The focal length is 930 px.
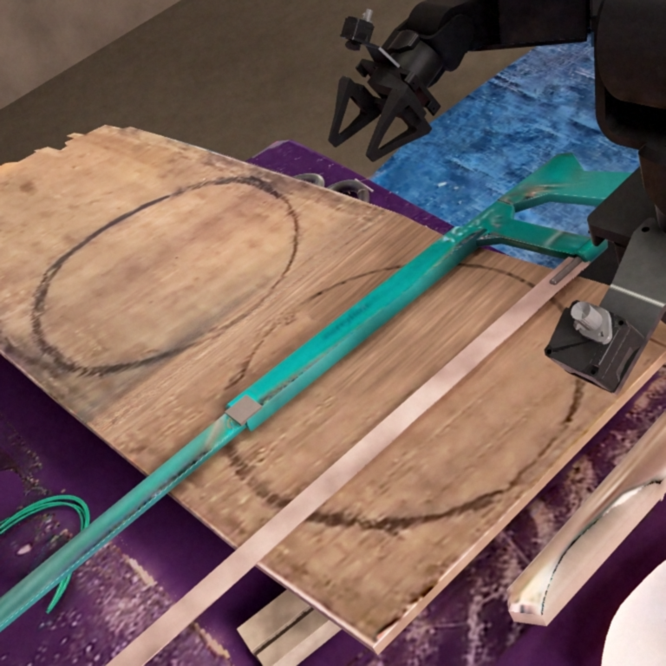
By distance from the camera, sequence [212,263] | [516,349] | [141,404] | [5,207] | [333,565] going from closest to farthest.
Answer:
[333,565]
[516,349]
[141,404]
[212,263]
[5,207]

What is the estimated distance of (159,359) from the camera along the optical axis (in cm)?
55.6

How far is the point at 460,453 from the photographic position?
442 millimetres

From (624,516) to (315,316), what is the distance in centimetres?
21.7

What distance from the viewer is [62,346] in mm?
591

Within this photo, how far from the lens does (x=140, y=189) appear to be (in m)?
0.72

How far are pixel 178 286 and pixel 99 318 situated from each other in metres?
0.06

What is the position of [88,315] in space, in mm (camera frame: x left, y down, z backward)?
(161, -12, -611)

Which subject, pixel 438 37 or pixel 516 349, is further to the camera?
pixel 438 37

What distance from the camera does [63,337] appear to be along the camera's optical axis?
0.60 metres

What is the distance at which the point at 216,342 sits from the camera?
554mm

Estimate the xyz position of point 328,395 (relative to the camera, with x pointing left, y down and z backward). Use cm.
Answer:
(0.3, 3.3, -49.5)

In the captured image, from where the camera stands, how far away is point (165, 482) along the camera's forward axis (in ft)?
1.54

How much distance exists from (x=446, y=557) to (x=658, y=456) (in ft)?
0.36

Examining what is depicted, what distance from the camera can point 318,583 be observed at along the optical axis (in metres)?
0.41

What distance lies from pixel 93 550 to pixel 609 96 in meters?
0.31

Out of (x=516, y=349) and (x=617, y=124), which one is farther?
(x=516, y=349)
